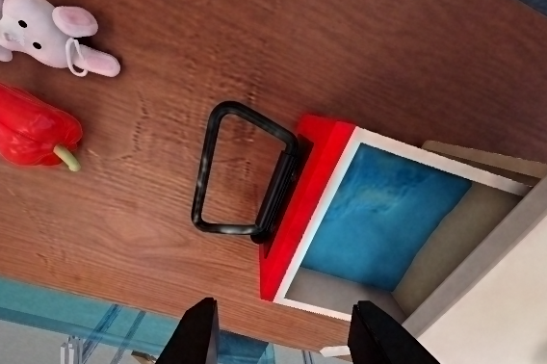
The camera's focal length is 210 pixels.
1. Would lining up on the bell pepper at pixel (1, 123) mean heading right?
No
2. Which way and how far, horizontally and vertically, to line the fingers up with point (163, 107)? Answer in a sentence.
To line the gripper up with point (163, 107), it should move 0.087 meters to the left and 0.080 meters up.
3. How far must the jaws travel forward to reach the level of the plush animal at pixel (28, 21)? Answer in a sentence.
Along the gripper's pointing direction, the plush animal at pixel (28, 21) lies ahead of the fingertips by 0.095 meters.
4. What is the separation between the fingertips and the drawer at pixel (279, 240)? Answer in a sentence.
The drawer at pixel (279, 240) is located 0.048 meters from the end effector's fingertips.
5. Where does the plush animal at pixel (28, 21) sit, left or right, with respect to the gripper? Answer in a sentence.
The lateral correction needed for the plush animal at pixel (28, 21) is to the left.
6. How far should the fingers shift up or down, in the wrist frame, to be in line with the bell pepper at pixel (1, 123)? Answer in a sentence.
The up/down move of the end effector in its own frame that lines it up with the bell pepper at pixel (1, 123) is 0.070 meters up.
7. What's the depth to the bell pepper at pixel (1, 123)? Answer in a sentence.
From where the picture was taken, the bell pepper at pixel (1, 123) is about 0.136 meters away.
